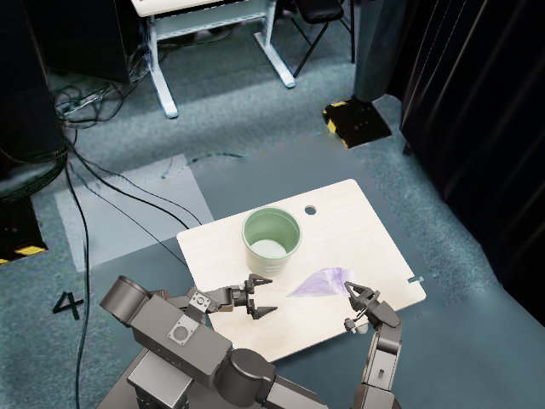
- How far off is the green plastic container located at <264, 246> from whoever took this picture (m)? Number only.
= 2.28
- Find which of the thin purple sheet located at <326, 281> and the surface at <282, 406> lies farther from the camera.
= thin purple sheet located at <326, 281>
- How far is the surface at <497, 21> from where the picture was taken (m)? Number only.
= 2.57
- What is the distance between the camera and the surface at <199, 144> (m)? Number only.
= 3.35
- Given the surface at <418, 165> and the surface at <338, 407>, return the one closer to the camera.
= surface at <338, 407>
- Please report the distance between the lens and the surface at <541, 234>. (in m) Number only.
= 2.67
